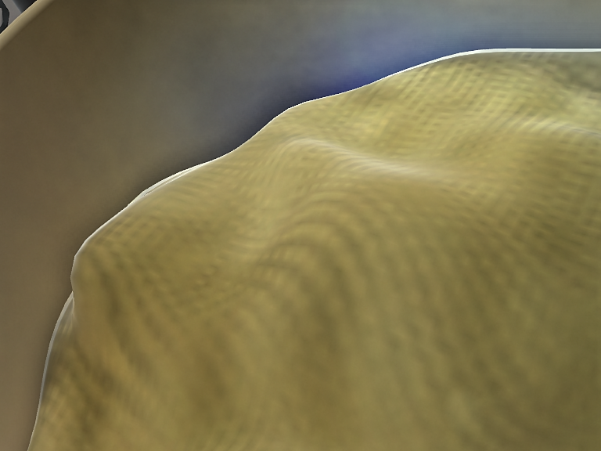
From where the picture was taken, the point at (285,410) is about 7.9 centimetres away.
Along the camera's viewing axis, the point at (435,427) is 7.5 centimetres out.
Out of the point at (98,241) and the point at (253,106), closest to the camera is the point at (98,241).
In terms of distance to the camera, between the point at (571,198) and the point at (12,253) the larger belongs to the point at (12,253).
